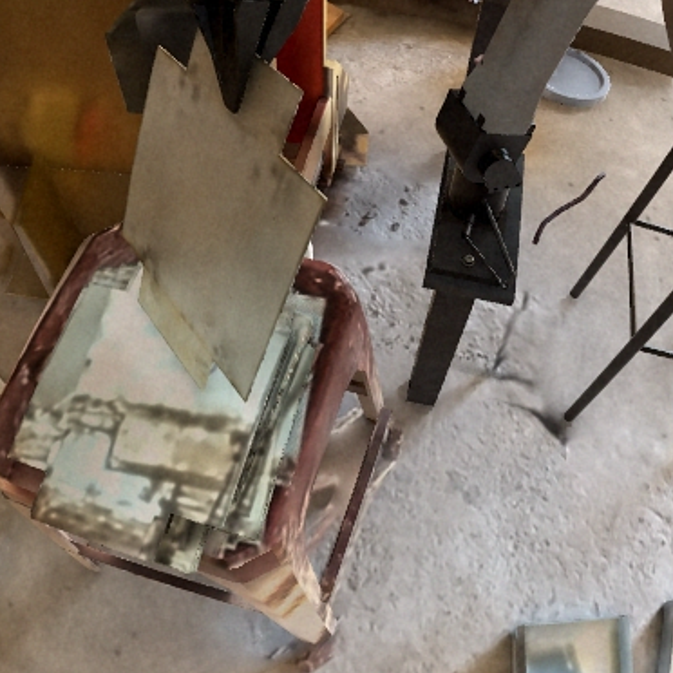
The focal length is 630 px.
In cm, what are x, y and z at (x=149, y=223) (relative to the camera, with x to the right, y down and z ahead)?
(-15.6, -9.6, 50.5)

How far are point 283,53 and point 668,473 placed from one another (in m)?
1.06

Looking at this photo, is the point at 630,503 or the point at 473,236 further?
the point at 630,503

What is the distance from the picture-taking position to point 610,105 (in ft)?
5.11

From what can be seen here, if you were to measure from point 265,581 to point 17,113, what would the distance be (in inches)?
33.33

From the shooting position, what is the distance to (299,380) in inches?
22.77

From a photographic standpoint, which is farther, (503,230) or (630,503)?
(630,503)

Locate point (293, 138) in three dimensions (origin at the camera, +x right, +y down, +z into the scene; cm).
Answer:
(-9.0, -41.9, 128.3)

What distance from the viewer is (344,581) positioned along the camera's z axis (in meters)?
0.96

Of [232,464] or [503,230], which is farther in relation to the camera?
[503,230]

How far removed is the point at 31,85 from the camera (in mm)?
862

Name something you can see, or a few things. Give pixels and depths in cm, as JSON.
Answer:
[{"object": "grey metal sheet", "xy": [198, 259], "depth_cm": 46.2}, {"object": "red stool", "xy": [341, 355], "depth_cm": 61.2}]

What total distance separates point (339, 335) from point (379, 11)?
1497mm

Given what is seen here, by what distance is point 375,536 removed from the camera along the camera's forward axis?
1.00m

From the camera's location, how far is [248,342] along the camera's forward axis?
1.448 ft

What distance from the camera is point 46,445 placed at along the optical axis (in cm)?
50.7

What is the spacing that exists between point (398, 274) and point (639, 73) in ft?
3.67

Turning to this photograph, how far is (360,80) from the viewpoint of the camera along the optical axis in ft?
5.11
